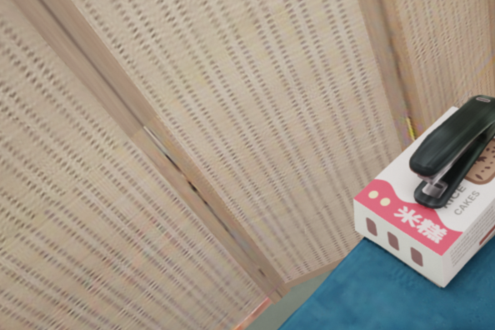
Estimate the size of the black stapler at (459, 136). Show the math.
Actual size ≈ 12.9 cm
Edges: (414, 199), (490, 95)
Apparent size = √((490 - 414)² + (199 - 95)²) = 129 px
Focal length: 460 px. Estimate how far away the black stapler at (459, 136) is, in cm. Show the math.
Depth = focal length × actual size / apparent size = 460 × 12.9 / 129 = 46.0 cm
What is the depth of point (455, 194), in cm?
44.8
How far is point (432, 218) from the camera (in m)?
0.44
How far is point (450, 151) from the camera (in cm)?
42.7
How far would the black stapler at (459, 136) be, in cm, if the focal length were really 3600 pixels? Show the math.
Depth = focal length × actual size / apparent size = 3600 × 12.9 / 129 = 360.0 cm
